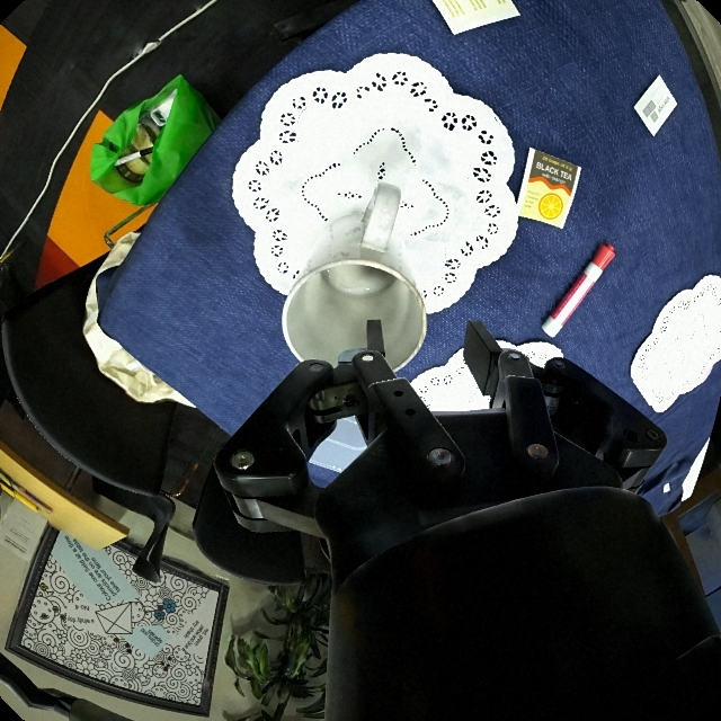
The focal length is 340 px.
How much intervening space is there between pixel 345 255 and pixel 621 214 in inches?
11.79

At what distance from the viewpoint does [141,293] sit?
0.331 m

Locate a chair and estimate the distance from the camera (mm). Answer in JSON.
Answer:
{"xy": [54, 354], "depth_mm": 441}

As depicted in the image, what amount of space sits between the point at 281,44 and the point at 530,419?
3.553 feet

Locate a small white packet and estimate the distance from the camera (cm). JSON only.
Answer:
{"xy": [653, 116], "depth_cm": 17.8}

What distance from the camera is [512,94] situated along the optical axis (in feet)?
0.657

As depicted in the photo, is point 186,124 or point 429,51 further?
point 186,124

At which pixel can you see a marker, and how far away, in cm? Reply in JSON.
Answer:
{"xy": [592, 270], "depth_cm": 28.2}

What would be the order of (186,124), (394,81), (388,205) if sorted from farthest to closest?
1. (186,124)
2. (394,81)
3. (388,205)

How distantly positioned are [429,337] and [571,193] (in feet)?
0.695

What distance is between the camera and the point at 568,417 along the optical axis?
0.393ft

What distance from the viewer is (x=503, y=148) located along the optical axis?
0.218 metres

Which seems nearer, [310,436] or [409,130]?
[310,436]

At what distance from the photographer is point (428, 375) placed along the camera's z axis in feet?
1.283

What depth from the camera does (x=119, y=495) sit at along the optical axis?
52.05 inches

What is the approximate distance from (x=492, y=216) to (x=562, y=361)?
0.673ft

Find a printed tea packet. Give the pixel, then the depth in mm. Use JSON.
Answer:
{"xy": [549, 185], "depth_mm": 244}

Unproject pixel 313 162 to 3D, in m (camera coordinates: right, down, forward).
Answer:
(-0.039, -0.164, 0.247)

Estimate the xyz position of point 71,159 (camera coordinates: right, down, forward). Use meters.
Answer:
(-1.065, -0.741, 0.768)

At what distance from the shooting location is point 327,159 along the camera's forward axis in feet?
0.805

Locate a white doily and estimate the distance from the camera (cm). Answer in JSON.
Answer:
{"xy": [656, 366], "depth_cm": 37.4}

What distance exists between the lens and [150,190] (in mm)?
698
